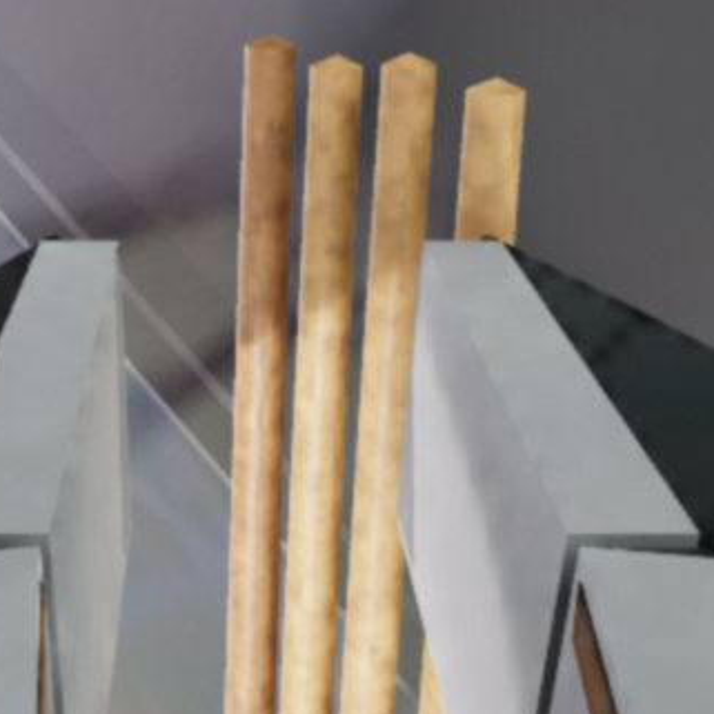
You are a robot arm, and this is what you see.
- Robot self-check: advance 3 cm in gripper direction; still short of the point at column 265, row 281? (Y/N)
- N.
- Vertically, in the tool's frame, how far is it from the tool tip's line to the point at column 265, row 281 in cm?
- 0.3 cm up.
- Is the separation between the point at column 430, row 96 and the tool tip below 1.1 cm? (Y/N)
- N.
- How far is the point at column 323, row 334 from the end effector fingertips in cm?
- Roughly 1.3 cm.
